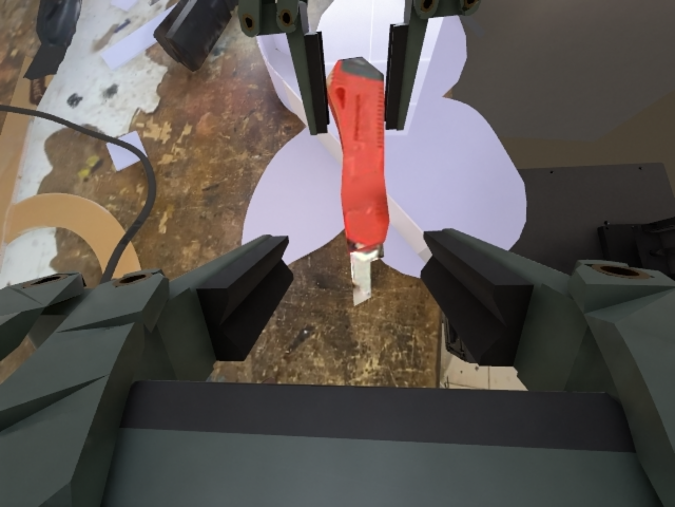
nearer item, the red utility knife at x=360, y=193 vs the thick black cable at x=47, y=116 ... the red utility knife
the point at x=639, y=221 rearward offset from the black clamp at x=209, y=17 ... 24.1 cm
nearest to cam (the small white square at x=121, y=154|the point at x=438, y=217) ... the point at x=438, y=217
nearest to cam (the point at x=430, y=156|the point at x=34, y=110) ... the point at x=430, y=156
distance from camera to the brown ring cutout at x=46, y=214 ... 31.9 cm
the point at x=532, y=214 depth from viewpoint ... 60.7 cm
